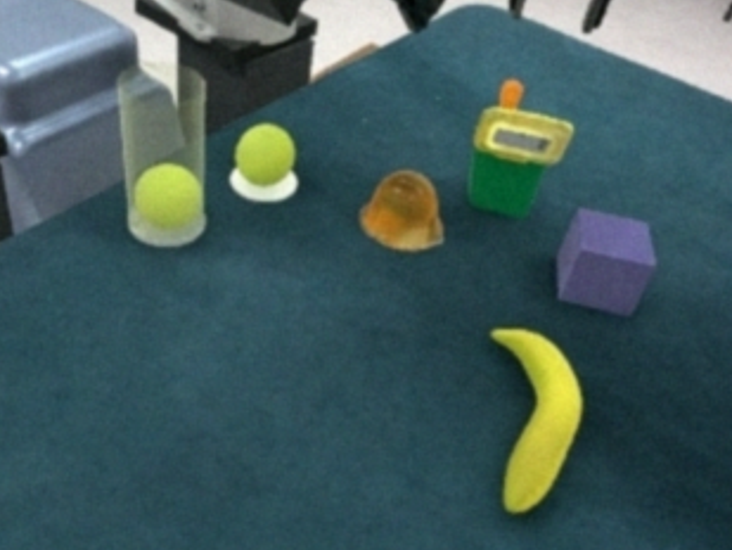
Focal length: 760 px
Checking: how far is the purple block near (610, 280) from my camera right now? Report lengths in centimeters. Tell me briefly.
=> That's 73.2 centimetres.
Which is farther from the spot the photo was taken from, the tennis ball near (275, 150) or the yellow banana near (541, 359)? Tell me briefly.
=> The tennis ball is farther.
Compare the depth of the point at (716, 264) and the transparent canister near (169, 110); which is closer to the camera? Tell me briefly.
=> Should be the transparent canister near (169, 110).
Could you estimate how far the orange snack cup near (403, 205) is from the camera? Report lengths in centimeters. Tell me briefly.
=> 76.0 centimetres.
